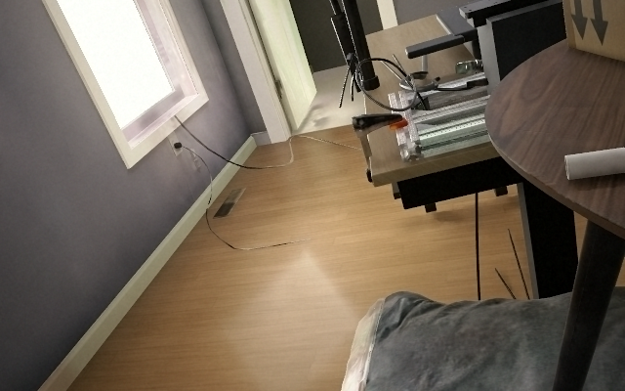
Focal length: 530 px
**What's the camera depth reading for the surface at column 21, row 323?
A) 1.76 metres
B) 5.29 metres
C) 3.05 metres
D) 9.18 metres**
A

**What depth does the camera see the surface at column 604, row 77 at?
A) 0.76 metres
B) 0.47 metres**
B

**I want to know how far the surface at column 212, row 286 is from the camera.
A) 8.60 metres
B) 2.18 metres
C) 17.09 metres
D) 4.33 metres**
B

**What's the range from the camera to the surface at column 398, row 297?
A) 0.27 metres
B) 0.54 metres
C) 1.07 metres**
C

